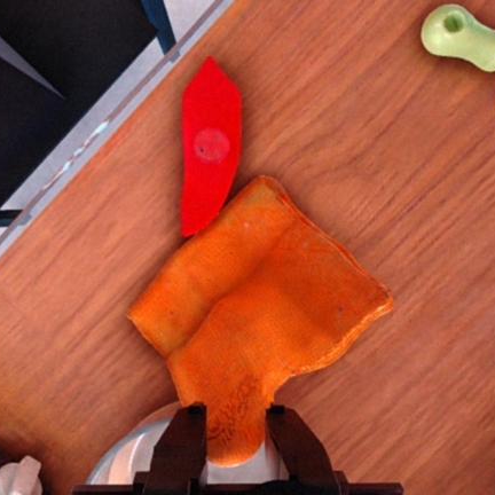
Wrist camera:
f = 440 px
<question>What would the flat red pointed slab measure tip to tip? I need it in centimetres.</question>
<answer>8.0</answer>
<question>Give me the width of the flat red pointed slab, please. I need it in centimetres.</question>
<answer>2.9</answer>
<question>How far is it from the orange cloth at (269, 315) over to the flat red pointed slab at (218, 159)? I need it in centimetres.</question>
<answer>8.1</answer>
